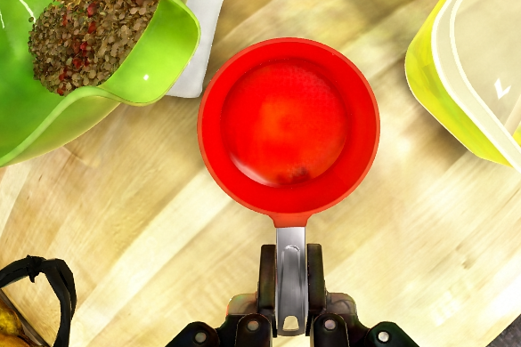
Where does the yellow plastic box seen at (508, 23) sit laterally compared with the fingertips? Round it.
Looks like 17 centimetres right.
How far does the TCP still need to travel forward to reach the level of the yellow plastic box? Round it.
Estimated 11 centimetres.
